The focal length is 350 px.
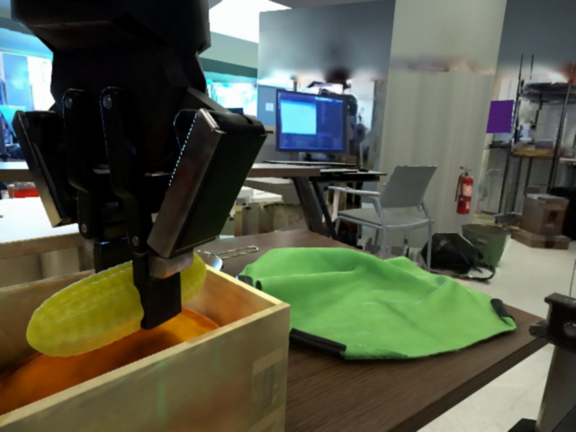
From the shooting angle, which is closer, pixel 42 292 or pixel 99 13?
pixel 99 13

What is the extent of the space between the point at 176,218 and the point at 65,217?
0.08 m

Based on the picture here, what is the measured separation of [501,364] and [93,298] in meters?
0.32

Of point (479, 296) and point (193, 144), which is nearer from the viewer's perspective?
point (193, 144)

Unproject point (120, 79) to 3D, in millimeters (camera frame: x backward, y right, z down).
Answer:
(-138, -67, -54)

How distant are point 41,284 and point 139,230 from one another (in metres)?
0.10

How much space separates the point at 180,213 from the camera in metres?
0.13

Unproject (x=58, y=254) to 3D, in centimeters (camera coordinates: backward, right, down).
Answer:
(-26.6, -17.6, 2.9)

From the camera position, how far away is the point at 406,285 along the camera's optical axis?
42.0 centimetres

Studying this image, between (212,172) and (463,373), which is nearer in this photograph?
(212,172)

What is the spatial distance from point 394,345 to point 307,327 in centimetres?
7.9

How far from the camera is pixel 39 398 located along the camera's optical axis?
0.15 metres

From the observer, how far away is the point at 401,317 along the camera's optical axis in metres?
0.35

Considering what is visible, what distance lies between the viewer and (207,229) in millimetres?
146

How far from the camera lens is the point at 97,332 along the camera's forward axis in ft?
0.47

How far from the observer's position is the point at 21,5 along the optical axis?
118mm

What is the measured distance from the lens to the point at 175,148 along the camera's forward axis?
0.15 m

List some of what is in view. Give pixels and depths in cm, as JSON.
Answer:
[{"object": "green cloth", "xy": [335, 306], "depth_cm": 37.4}, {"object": "silver pan", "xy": [208, 260], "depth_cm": 45.6}, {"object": "yellow corn", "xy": [117, 312], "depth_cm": 14.9}]
